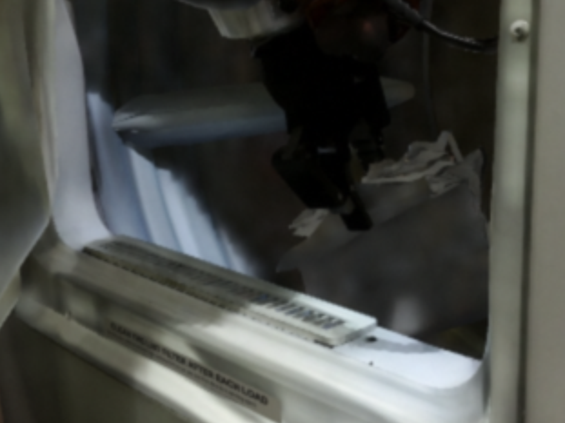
**How much farther from the viewer is point column 157, row 269 than point column 513, row 118? Use metres. No need to be exact. Tell me briefly.**
Looks like 0.31 m.

**What depth would a depth sensor at the camera report for point column 160, row 158? Use metres. No need to be exact. Answer in a sentence.**
Point column 160, row 158 sits about 0.89 m away.

**In terms of distance from the camera, does point column 516, row 53 exceed point column 347, row 40? (Y/N)**
N

**Camera distance of point column 555, row 367? Use metres. No need to be exact. Answer in a sentence.**
Its depth is about 0.30 m.

**What's the range from the camera to point column 342, row 403? Use metres. No need to be exact. Answer in a sentence.**
It's 0.44 m away.

